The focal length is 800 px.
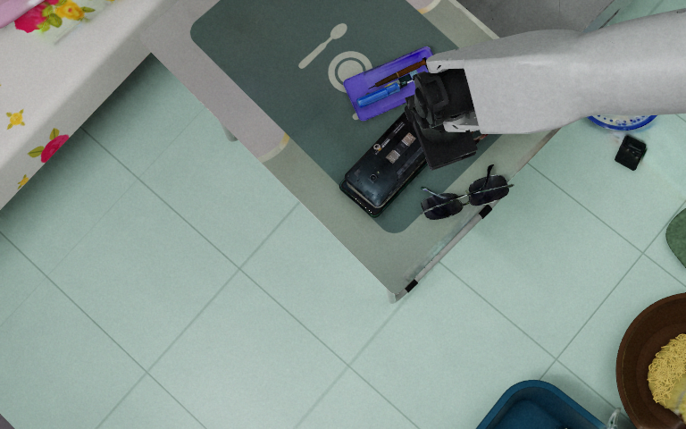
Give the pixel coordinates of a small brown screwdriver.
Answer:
[405,72]

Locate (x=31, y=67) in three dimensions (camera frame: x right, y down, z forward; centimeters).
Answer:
(-56.9, -26.9, 145.9)

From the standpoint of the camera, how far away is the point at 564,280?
67.35 inches

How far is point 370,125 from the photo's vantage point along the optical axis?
123.5 cm

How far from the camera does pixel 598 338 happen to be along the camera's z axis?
1680mm

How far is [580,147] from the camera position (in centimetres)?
177.2

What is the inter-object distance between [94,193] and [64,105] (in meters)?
0.39

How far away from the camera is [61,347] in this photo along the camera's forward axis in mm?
1752

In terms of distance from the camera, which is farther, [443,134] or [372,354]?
[372,354]

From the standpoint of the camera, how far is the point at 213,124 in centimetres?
184.1

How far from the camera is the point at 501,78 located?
0.87 meters

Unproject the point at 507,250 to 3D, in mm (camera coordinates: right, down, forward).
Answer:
(358, 79, 1733)

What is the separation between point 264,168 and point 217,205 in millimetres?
135

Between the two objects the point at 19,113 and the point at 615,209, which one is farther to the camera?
the point at 615,209

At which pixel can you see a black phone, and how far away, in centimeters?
(357, 199), 119.8 centimeters

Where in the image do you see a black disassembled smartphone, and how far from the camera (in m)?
(397, 143), 1.187 m

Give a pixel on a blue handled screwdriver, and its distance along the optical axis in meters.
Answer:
(372, 96), 1.227 meters

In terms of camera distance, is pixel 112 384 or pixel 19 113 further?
pixel 112 384

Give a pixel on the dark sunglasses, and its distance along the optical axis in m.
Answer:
(490, 189), 1.179 m

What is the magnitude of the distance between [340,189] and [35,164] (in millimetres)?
664

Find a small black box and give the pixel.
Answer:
(627, 158)

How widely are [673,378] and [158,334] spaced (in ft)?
3.54

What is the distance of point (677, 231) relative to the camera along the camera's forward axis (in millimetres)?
1703
